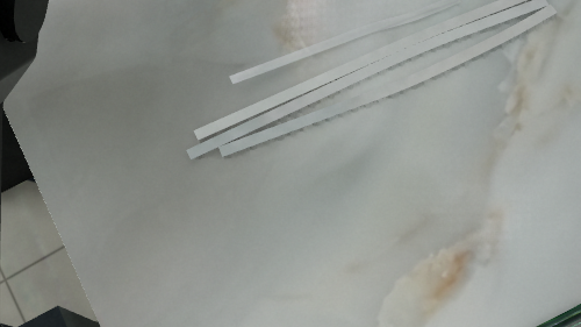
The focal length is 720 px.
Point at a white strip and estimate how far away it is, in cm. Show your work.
Location: (366, 98)
Edge pixels: (222, 156), (557, 12)
Span in pixels = sqrt((557 - 222)^2 + (156 - 12)^2) = 365 px
Physical span ≈ 32.2 cm
Distance from the camera = focal length * physical span / span in pixels = 720 * 32.2 / 365 = 63.5 cm
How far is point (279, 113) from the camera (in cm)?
61.9
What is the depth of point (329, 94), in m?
0.62
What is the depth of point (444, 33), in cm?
63.2
